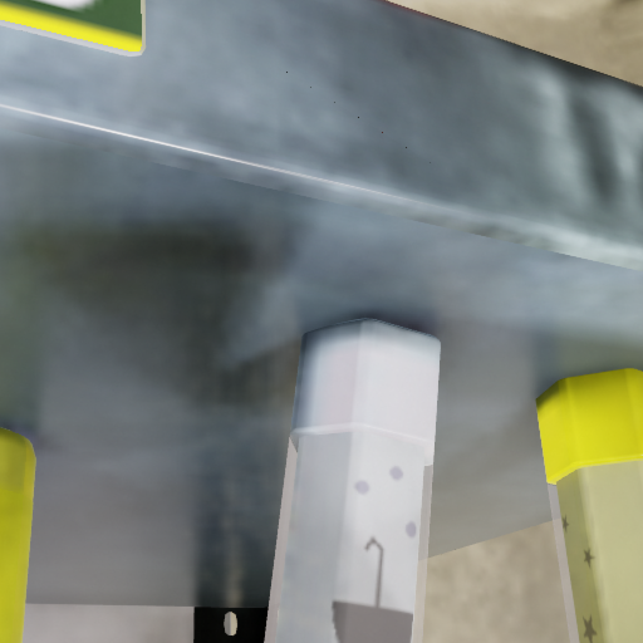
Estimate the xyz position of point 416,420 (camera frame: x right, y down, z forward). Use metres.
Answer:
(0.013, 0.014, 0.124)

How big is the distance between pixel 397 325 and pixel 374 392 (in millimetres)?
11

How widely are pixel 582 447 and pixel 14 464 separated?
0.339 ft

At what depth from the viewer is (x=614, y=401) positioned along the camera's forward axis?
15.2cm

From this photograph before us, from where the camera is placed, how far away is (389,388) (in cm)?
12.4

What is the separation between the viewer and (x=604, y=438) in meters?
0.150

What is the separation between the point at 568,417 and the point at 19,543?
0.102 meters

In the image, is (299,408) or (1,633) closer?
(299,408)

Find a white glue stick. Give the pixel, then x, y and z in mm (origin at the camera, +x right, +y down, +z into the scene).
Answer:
(399,361), at (11, 6, 126)

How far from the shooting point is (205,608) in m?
0.457

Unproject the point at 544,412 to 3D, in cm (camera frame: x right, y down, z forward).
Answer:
(4.1, 1.7, 16.2)

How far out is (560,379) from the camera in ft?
0.514

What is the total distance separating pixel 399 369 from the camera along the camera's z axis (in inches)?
4.96

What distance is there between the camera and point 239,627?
18.14 inches

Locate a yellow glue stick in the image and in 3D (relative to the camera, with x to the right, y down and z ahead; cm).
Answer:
(567, 422), at (4.2, 1.7, 15.3)

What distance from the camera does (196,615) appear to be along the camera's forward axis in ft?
1.486

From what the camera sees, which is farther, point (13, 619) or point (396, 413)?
point (13, 619)
